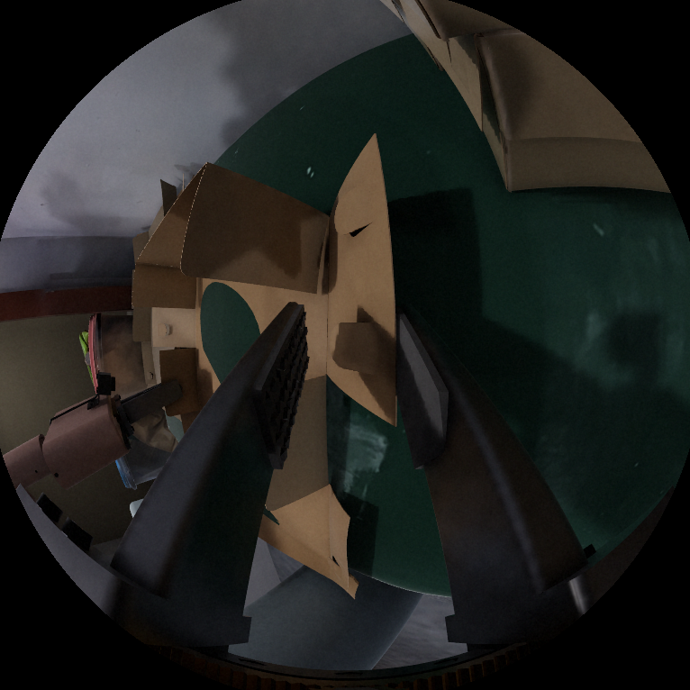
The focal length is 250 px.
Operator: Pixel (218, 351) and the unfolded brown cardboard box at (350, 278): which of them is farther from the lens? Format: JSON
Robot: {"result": "pixel (218, 351)"}
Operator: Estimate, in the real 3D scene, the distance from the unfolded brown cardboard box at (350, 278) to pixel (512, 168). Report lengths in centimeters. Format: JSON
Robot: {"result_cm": 9.0}
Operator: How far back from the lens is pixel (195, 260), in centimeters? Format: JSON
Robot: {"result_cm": 9.2}
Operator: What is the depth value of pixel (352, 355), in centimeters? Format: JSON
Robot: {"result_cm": 9.7}
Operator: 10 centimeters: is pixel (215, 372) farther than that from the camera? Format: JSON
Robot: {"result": true}
